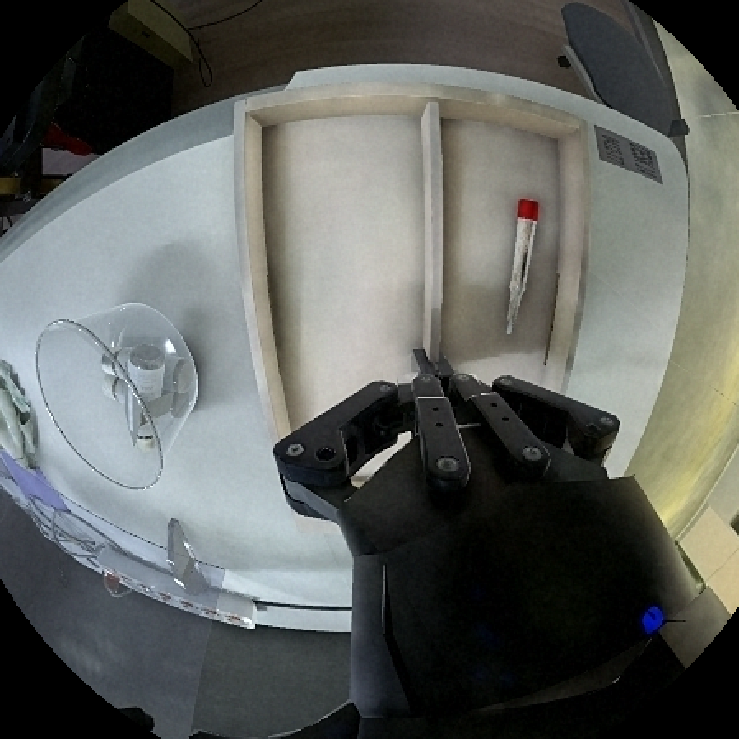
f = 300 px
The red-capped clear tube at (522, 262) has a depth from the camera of 14.1 centimeters.
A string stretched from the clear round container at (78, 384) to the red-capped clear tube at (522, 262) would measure 31.2 centimeters.
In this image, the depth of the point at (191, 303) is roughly 17.1 centimeters.
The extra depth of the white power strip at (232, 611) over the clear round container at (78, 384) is 18.0 centimeters.
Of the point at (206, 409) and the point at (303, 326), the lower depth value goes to the point at (303, 326).
